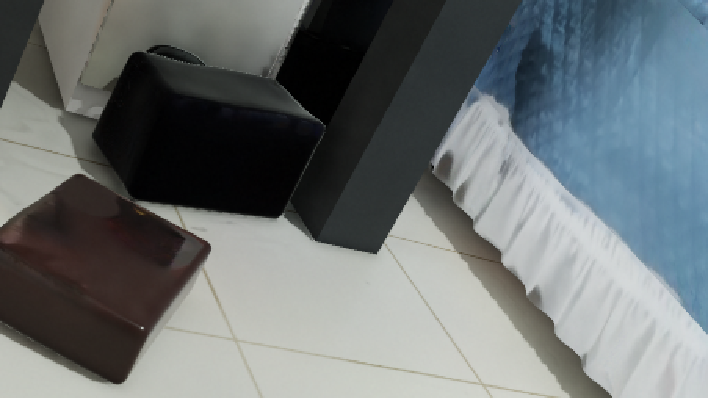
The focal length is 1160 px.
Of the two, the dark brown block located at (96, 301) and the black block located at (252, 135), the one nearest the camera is the dark brown block.
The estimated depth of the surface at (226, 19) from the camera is 6.9 ft.
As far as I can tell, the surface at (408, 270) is 7.2 ft from the camera.
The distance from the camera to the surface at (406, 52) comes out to 6.6 ft.
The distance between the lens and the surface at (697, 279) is 6.1 ft.
